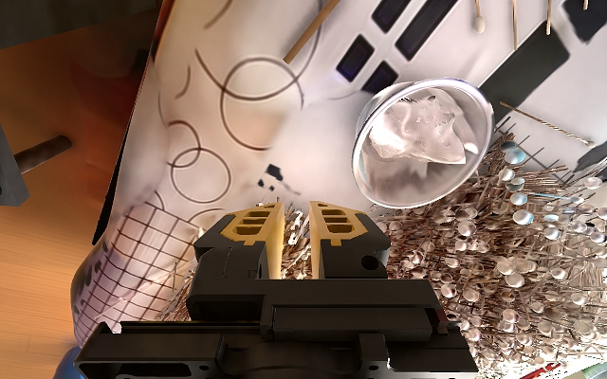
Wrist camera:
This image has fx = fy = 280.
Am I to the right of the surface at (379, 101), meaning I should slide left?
nope
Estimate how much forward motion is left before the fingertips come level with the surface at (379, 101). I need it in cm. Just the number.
3.0
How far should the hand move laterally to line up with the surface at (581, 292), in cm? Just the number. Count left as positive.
-25.7
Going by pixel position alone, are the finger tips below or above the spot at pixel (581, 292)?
above
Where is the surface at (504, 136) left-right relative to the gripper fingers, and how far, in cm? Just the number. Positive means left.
-15.5
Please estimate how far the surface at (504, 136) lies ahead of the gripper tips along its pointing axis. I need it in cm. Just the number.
6.8
